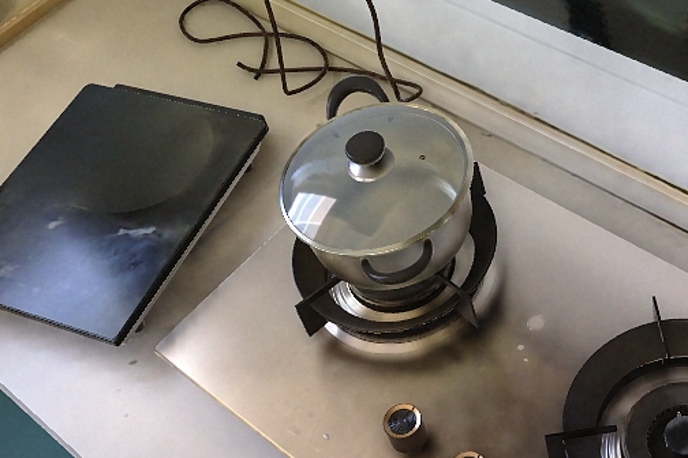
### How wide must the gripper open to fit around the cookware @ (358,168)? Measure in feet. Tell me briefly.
0.7 ft wide.

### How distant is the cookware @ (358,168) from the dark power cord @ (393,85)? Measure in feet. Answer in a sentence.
It's about 0.7 ft.

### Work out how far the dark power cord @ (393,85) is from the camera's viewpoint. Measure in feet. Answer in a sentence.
I'd estimate 4.5 ft.

